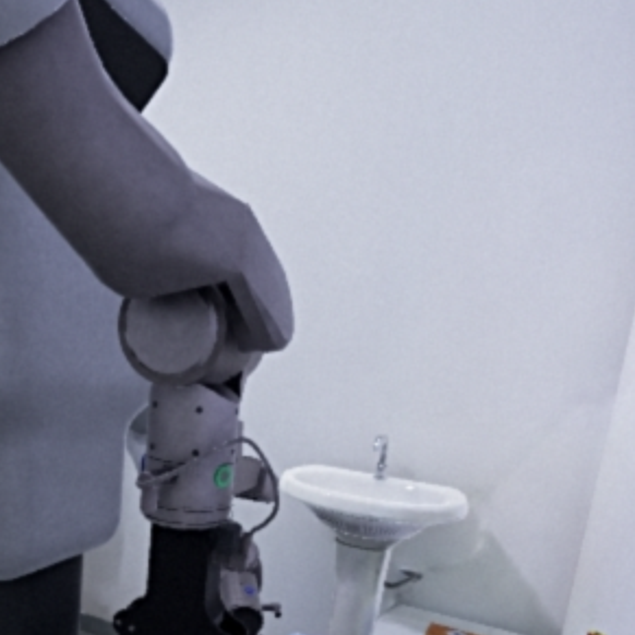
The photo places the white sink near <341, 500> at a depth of 111.4 cm.
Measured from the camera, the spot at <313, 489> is 115.8 cm away.
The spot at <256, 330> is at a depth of 29.5 cm.
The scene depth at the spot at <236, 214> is 29.2 cm.
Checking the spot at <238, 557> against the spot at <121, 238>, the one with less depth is the spot at <121, 238>.
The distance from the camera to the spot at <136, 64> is 53.1 cm.
